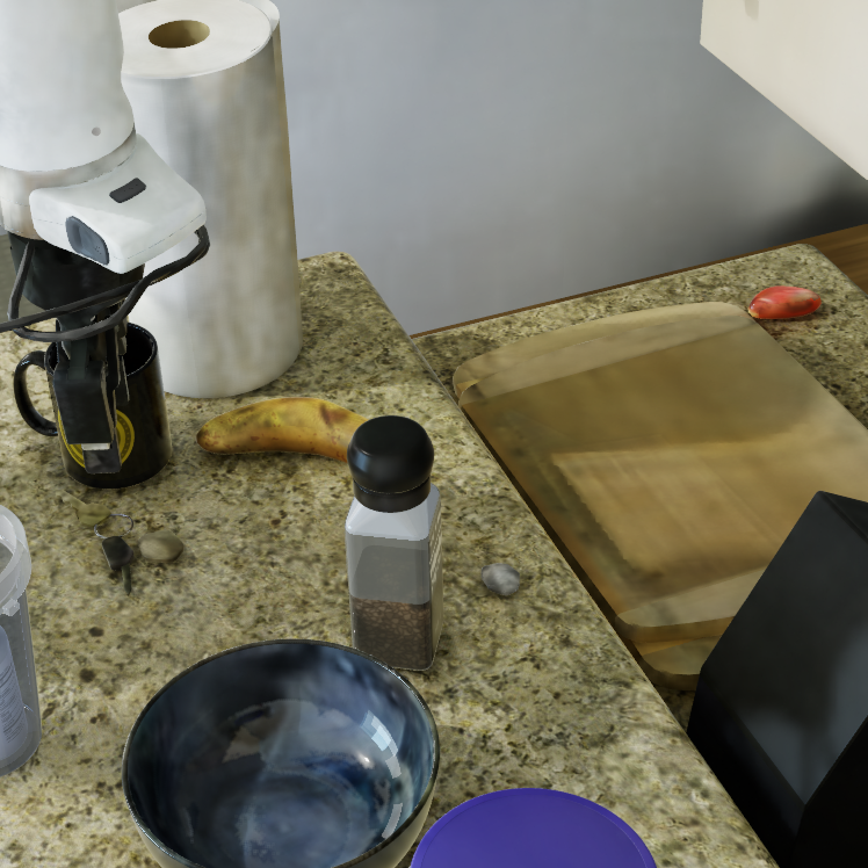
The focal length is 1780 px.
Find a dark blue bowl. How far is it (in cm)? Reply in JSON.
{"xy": [211, 795], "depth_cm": 107.4}
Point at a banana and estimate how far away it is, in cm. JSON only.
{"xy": [289, 434], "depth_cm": 133.1}
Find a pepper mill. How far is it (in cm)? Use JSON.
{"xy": [390, 544], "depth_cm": 108.9}
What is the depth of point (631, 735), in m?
1.098
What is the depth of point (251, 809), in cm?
106.6
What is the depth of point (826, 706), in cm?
107.1
